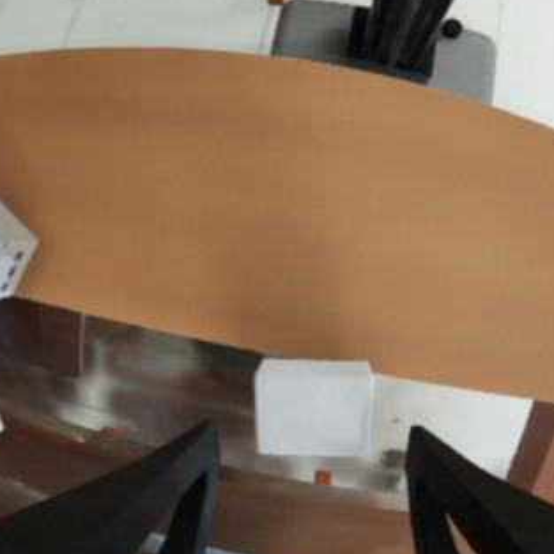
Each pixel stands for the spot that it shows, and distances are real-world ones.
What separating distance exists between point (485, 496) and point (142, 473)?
0.204 feet

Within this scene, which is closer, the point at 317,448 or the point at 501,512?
the point at 501,512

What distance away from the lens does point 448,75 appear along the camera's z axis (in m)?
0.732

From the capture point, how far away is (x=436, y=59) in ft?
2.401

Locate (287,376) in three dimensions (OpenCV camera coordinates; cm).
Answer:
(0.3, 2.7, 11.2)

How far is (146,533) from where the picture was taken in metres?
0.062

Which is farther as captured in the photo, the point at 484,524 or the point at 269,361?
the point at 269,361

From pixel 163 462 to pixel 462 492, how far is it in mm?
58

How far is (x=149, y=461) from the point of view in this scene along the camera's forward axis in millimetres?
77

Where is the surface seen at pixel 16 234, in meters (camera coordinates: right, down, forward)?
(-0.089, -0.016, 0.126)

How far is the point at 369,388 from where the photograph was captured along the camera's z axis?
0.109 metres

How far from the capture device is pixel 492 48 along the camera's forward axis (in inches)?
28.30

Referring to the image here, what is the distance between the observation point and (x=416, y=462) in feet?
0.308

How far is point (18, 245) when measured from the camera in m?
0.123

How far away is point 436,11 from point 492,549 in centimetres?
57.8

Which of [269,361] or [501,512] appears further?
[269,361]

